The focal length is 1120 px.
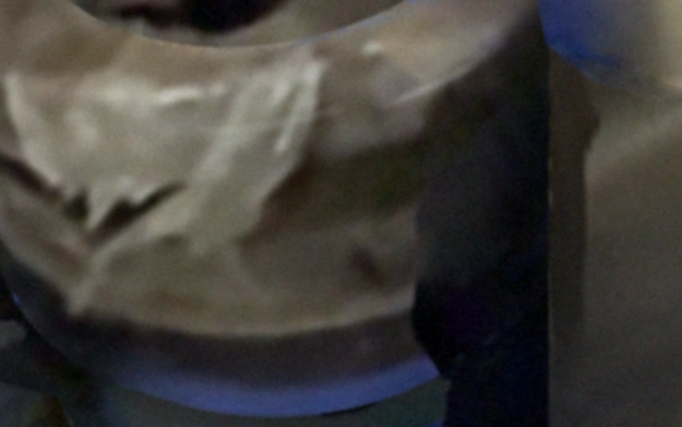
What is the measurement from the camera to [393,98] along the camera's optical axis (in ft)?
0.557

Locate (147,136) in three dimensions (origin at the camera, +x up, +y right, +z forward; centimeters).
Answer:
(1.2, -2.9, 17.0)

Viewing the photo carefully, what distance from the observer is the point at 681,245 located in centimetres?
12.2

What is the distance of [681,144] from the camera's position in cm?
11.5

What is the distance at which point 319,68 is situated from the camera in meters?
0.172

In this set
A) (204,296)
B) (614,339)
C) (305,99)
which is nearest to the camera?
(614,339)

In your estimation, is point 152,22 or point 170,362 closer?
point 170,362

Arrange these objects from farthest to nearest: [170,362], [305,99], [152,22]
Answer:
[152,22] > [170,362] > [305,99]

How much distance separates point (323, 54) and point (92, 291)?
6.6 centimetres

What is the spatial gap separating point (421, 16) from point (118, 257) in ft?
0.221

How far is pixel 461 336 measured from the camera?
223 millimetres

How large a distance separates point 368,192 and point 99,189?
4.3cm

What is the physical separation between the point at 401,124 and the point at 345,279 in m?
0.035

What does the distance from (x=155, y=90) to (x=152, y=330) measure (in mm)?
55

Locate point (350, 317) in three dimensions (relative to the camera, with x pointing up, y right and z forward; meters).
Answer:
(-0.019, 0.002, 0.201)

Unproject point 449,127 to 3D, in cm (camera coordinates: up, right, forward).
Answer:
(1.3, 1.7, 17.5)

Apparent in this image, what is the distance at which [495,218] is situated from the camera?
0.202 metres

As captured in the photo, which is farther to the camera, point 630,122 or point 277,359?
point 277,359

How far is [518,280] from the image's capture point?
0.743 ft

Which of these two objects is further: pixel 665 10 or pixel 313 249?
pixel 313 249

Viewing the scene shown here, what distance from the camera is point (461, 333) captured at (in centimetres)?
22.2

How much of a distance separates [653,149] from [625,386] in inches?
1.65

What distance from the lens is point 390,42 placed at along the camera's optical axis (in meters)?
0.174
